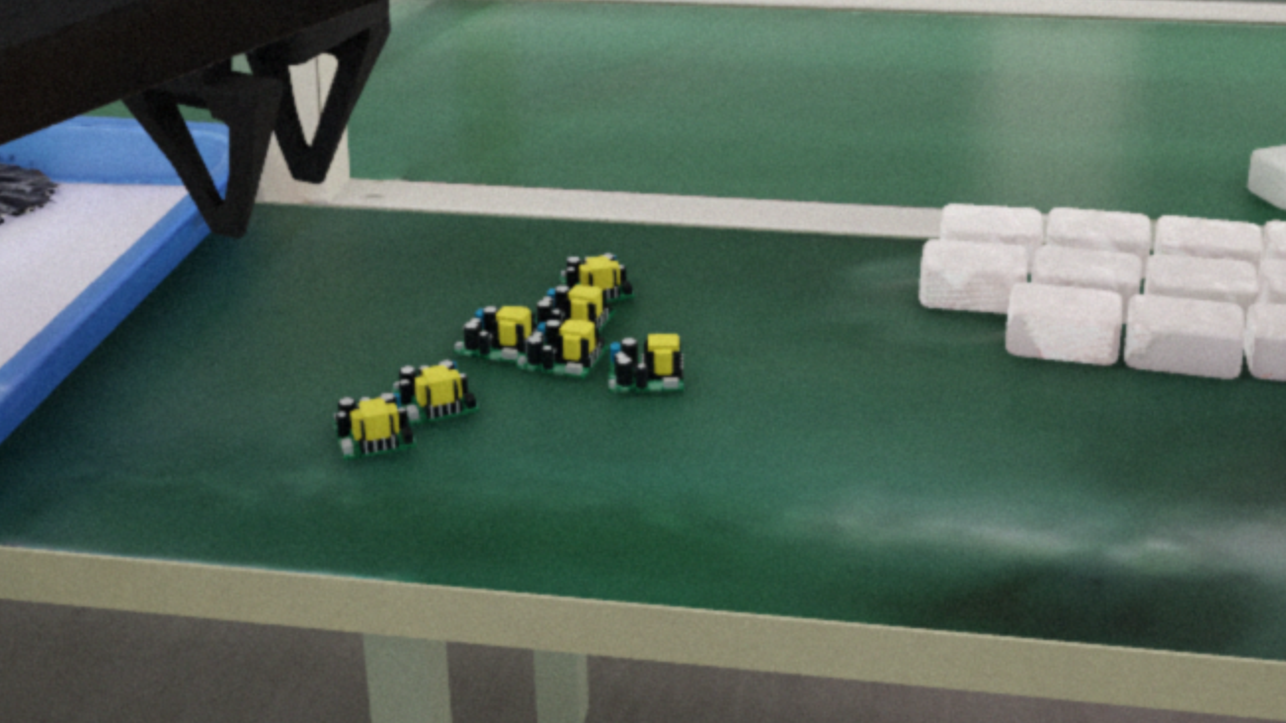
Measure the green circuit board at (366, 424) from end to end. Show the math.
Physical span ≈ 3.2 cm
Edge pixels: (336, 430), (408, 417)
Span in pixels = √((408 - 336)² + (430 - 417)²) = 73 px
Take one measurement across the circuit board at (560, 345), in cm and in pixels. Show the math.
Physical span ≈ 3.9 cm
Edge pixels: (525, 340), (604, 353)
Span in pixels = √((604 - 525)² + (353 - 340)²) = 80 px
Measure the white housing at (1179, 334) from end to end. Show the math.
Physical span ≈ 5.3 cm
Edge pixels: (1126, 329), (1244, 342)
Span in pixels = √((1244 - 1126)² + (342 - 329)²) = 119 px
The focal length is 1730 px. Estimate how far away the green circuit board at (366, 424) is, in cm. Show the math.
Depth = focal length · physical span / span in pixels = 1730 · 3.2 / 73 = 75.8 cm
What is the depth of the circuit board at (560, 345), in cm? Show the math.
Depth = focal length · physical span / span in pixels = 1730 · 3.9 / 80 = 84.3 cm
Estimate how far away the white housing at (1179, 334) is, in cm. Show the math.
Depth = focal length · physical span / span in pixels = 1730 · 5.3 / 119 = 77.1 cm
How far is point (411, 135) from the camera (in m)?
1.124
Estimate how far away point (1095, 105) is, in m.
1.151
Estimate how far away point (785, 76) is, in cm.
121.7
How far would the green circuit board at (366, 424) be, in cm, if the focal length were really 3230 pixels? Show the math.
Depth = focal length · physical span / span in pixels = 3230 · 3.2 / 73 = 141.6 cm
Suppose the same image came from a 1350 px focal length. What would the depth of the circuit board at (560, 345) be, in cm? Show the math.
Depth = focal length · physical span / span in pixels = 1350 · 3.9 / 80 = 65.8 cm
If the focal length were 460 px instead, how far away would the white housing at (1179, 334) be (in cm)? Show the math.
Depth = focal length · physical span / span in pixels = 460 · 5.3 / 119 = 20.5 cm
